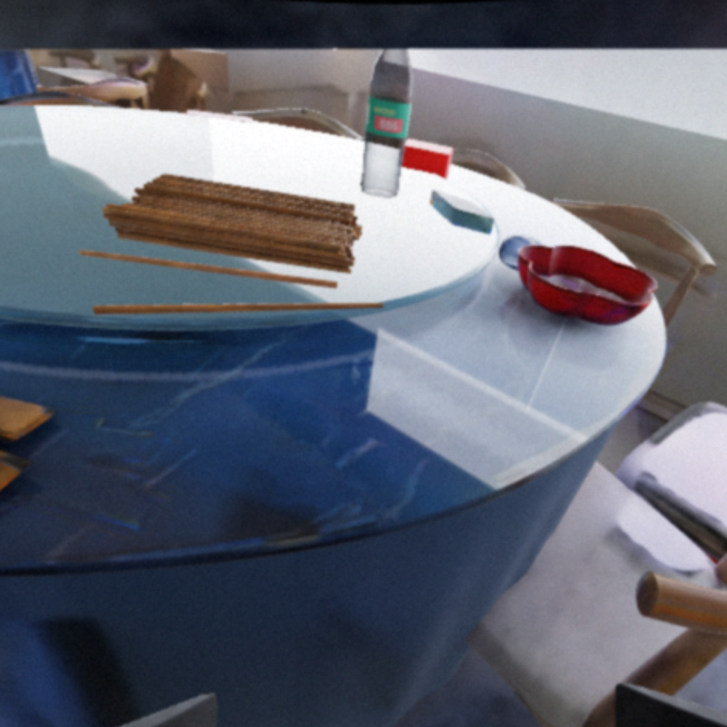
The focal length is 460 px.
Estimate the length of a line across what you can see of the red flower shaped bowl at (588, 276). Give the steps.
Actual size ≈ 16.8 cm
Opposite edges: (518, 268), (651, 301)
Size in pixels = sqrt((651 - 518)^2 + (301 - 268)^2) = 137 px
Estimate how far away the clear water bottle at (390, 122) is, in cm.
70.1
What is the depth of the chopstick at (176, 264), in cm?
44.2
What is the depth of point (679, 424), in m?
1.022
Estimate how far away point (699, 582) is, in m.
0.713
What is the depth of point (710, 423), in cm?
104.1
